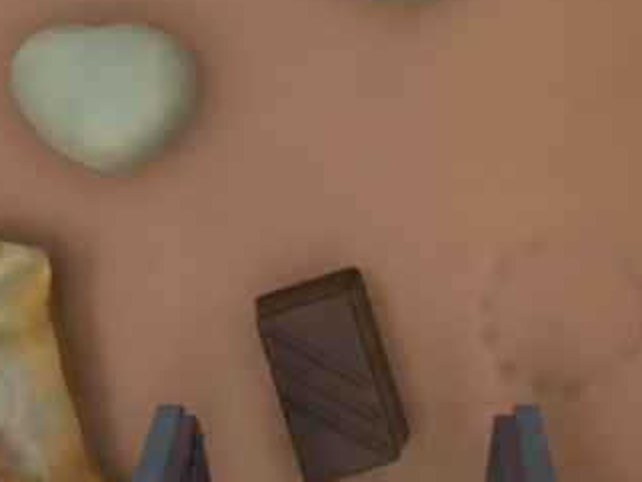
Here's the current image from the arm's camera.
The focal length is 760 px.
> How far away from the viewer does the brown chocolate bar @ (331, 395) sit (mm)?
138 mm
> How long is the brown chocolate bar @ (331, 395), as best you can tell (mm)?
36 mm
